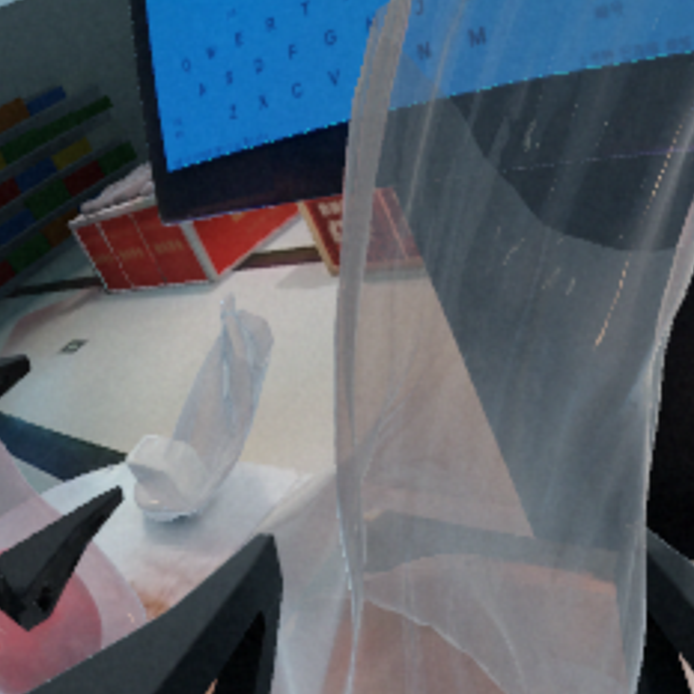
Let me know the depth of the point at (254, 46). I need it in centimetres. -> The camera sees the point at (254, 46) at a depth of 27.8 centimetres.
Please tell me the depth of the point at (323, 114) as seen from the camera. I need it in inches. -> The estimated depth of the point at (323, 114) from the camera is 10.3 inches.
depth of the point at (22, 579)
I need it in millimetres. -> In camera coordinates, the point at (22, 579) has a depth of 257 millimetres.
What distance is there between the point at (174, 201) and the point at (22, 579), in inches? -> The real-world distance between the point at (174, 201) and the point at (22, 579) is approximately 8.0 inches.
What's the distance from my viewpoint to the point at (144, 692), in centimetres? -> The point at (144, 692) sits 6.9 centimetres from the camera.
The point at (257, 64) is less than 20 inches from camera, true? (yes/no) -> yes
